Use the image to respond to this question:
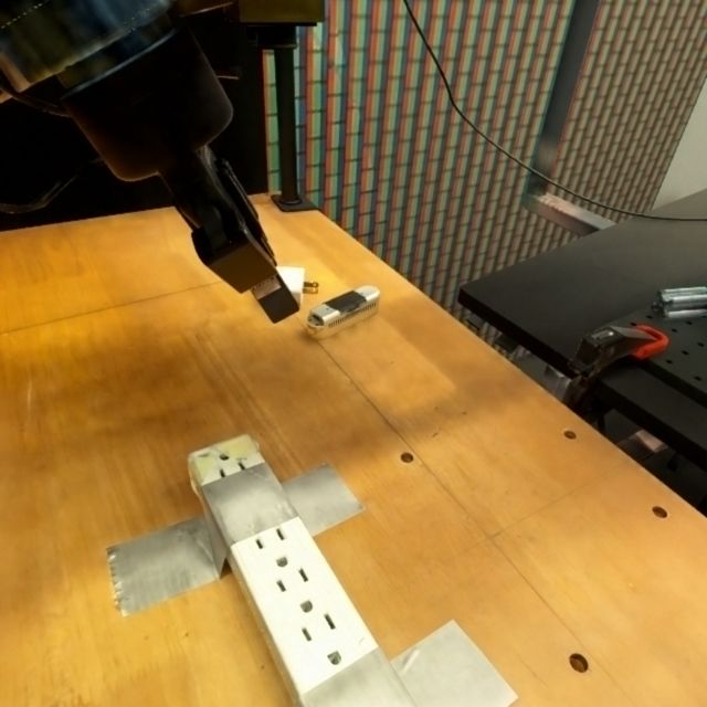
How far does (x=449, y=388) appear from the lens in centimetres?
45.3

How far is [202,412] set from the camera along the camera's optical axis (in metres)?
0.41

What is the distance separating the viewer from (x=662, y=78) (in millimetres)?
1328

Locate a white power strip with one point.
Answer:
(266, 569)

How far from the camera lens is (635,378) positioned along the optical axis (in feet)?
1.49

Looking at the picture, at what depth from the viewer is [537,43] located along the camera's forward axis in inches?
41.92

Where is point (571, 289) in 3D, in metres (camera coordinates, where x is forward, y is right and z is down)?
(0.570, 0.232, -0.068)

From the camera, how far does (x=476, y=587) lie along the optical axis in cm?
31.2

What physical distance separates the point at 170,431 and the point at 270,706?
202 millimetres

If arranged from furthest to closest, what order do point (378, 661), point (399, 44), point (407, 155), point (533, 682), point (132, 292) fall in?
point (407, 155) → point (399, 44) → point (132, 292) → point (533, 682) → point (378, 661)

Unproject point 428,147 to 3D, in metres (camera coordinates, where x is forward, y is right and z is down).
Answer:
(1.064, 0.148, -0.410)

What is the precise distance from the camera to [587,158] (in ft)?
4.41

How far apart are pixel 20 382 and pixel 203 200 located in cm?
26.3

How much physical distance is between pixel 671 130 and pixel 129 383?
1.61 m

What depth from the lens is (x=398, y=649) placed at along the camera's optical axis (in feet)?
0.93

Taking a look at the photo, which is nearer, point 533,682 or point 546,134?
point 533,682

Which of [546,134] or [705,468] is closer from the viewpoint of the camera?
[705,468]
